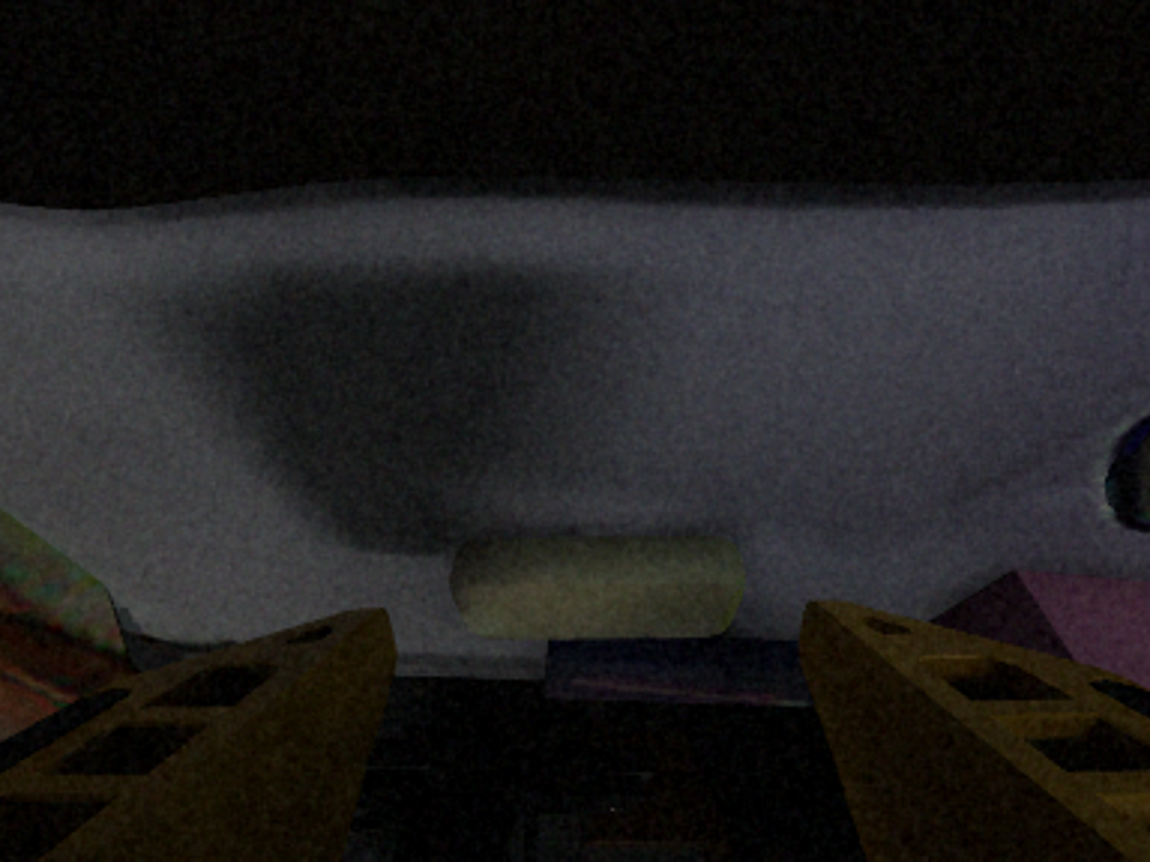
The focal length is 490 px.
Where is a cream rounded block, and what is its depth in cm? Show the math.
Position in the image: (519, 600)
Edges: (452, 590), (745, 584)
Size in pixels = √((745 - 452)² + (590 - 584)²) = 293 px
Actual size ≈ 5.7 cm
Depth = focal length · actual size / size in pixels = 490 · 5.7 / 293 = 9.5 cm
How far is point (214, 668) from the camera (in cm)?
6.9
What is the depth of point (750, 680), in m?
0.146
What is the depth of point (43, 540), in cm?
10.7
